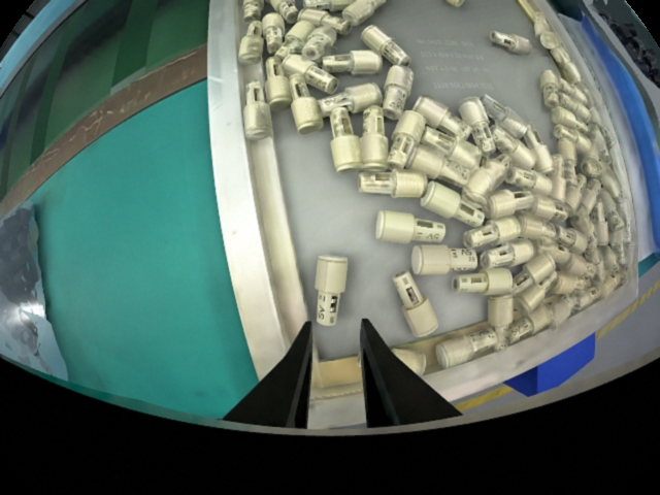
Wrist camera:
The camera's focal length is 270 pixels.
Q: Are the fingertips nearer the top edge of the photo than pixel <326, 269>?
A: No.
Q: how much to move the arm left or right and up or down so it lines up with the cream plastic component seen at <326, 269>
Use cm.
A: 0.5 centimeters left and 0.9 centimeters up, then it's aligned.
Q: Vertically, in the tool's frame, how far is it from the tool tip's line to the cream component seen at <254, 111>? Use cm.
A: Approximately 10.1 centimeters up.
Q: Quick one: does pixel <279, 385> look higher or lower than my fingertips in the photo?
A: Pixel <279, 385> is lower in the photo.
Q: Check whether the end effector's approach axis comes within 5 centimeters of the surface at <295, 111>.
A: no
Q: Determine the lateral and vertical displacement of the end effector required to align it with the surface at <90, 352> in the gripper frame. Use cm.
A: That's 27.8 centimeters left and 10.1 centimeters down.
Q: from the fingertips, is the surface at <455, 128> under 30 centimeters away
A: yes
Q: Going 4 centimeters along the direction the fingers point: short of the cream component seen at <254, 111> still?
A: yes
